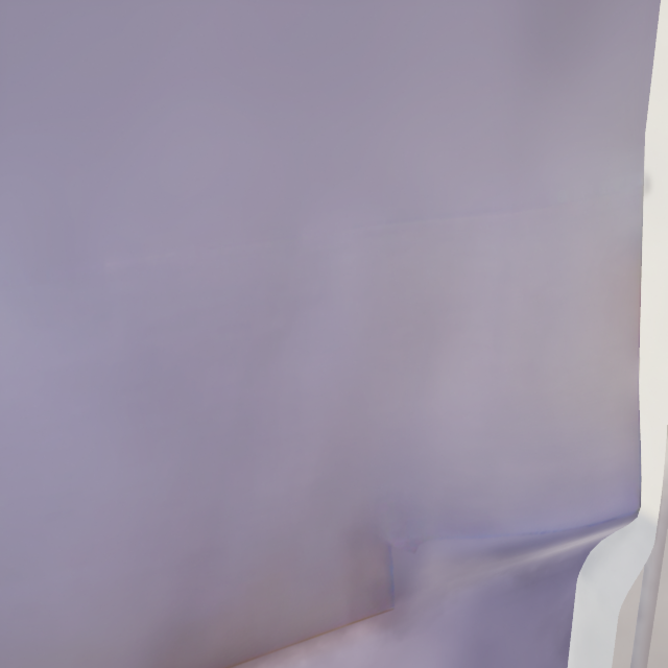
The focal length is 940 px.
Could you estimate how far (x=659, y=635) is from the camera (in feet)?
7.608

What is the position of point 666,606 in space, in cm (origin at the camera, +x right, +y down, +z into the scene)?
(85.8, 70.5, 242.1)

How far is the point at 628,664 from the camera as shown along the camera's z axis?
2.223m

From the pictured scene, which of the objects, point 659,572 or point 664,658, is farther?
point 664,658

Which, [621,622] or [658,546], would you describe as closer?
[658,546]

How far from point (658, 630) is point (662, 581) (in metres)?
0.213

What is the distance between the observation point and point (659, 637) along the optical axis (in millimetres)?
2312

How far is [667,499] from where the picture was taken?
4.298 feet

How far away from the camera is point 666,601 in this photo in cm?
244.1

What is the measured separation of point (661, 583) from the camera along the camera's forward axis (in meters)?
2.511

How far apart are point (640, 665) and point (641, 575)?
3.935 feet

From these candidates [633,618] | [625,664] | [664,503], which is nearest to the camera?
[664,503]

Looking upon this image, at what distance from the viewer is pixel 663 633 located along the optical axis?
2.326m

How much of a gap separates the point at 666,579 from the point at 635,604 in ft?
0.515

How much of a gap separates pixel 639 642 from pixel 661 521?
21.3 cm

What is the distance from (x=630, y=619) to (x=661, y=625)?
0.073m

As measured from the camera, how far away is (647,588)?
4.486 feet

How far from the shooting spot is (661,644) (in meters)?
2.287

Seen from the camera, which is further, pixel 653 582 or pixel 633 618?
pixel 633 618

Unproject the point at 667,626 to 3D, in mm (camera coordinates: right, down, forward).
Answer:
(835, 733, 2348)

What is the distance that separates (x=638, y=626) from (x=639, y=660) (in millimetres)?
57

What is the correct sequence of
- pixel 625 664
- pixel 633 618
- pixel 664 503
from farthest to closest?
pixel 633 618 > pixel 625 664 > pixel 664 503

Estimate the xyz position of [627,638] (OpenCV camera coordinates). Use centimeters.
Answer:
(72.3, 74.9, 230.9)
